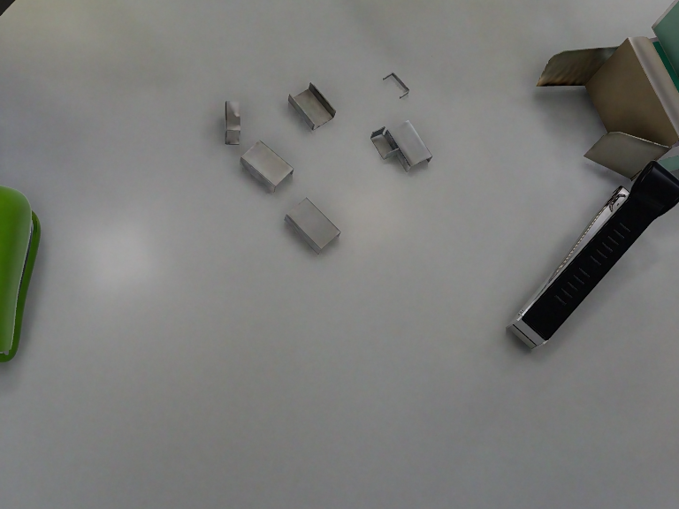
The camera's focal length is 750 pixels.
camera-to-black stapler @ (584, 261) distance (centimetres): 30.2
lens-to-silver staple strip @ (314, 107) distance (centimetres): 33.5
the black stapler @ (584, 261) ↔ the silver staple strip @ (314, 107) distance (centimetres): 13.4
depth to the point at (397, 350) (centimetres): 30.4
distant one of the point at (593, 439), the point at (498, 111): point at (498, 111)
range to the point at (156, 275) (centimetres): 29.7
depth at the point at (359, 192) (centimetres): 32.6
